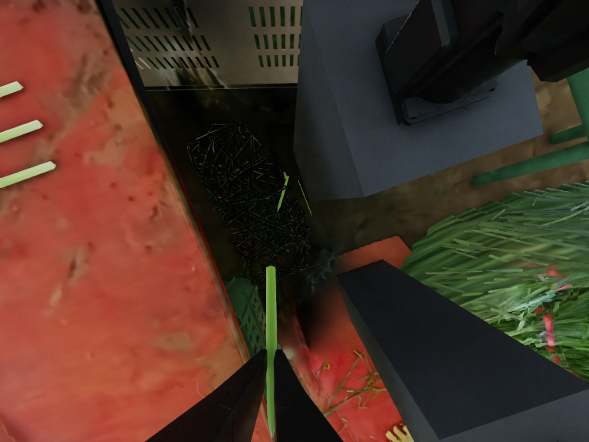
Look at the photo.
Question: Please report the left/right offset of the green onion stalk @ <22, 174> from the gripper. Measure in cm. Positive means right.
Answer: -16.8

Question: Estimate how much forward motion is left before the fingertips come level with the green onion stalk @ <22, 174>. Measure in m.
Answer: 0.016

